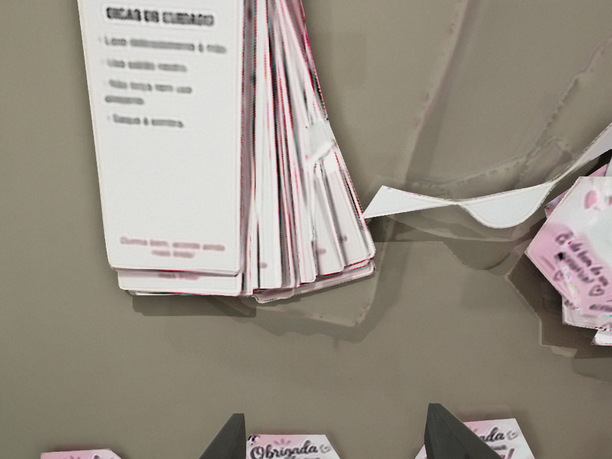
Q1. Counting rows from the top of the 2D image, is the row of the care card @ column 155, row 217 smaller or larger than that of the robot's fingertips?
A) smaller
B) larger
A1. A)

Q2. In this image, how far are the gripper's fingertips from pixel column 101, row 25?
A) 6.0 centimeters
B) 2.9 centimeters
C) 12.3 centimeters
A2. C)

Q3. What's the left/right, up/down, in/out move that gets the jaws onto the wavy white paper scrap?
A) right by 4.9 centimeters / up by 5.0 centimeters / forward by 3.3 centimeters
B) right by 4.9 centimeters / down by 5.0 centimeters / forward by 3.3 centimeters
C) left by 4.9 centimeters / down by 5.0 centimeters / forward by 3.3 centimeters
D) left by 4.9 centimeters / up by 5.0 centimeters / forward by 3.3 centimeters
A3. A)

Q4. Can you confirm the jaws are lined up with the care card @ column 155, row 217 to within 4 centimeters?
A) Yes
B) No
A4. B)

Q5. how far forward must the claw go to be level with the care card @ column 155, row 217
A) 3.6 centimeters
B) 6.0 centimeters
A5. A)

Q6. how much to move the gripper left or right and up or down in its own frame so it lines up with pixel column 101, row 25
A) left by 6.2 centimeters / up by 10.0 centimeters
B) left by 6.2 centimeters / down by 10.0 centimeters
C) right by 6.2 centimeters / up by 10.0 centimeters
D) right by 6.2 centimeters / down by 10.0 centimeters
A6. A)

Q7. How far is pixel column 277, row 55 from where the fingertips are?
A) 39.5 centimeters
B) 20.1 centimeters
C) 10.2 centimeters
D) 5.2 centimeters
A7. C)

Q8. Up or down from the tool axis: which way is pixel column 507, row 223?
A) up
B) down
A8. A)

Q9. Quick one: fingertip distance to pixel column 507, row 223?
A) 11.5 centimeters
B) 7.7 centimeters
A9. B)

